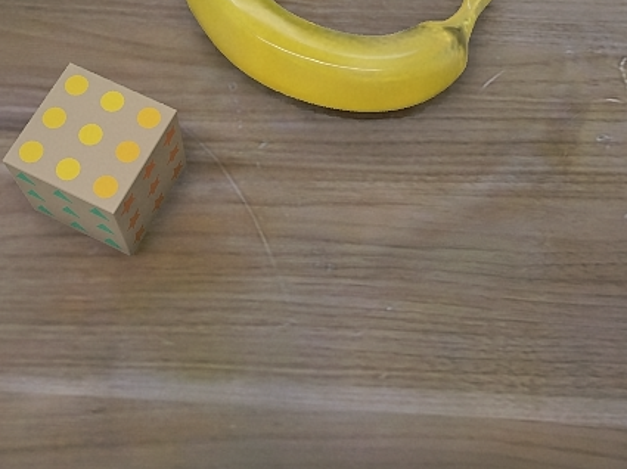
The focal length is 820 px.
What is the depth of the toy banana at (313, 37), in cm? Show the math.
Real size ≈ 13.5 cm
Opposite edges: (203, 30), (467, 48)
Size in the image = sqrt((467 - 203)^2 + (48 - 30)^2) = 265 px
Depth = focal length * real size / size in the image = 820 * 13.5 / 265 = 41.8 cm
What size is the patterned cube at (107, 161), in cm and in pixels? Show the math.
Real size ≈ 7.5 cm
Opposite edges: (32, 117), (166, 196)
Size in the image = sqrt((166 - 32)^2 + (196 - 117)^2) = 156 px
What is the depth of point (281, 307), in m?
0.387
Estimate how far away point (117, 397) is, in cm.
36.9
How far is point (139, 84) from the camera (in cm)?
43.4
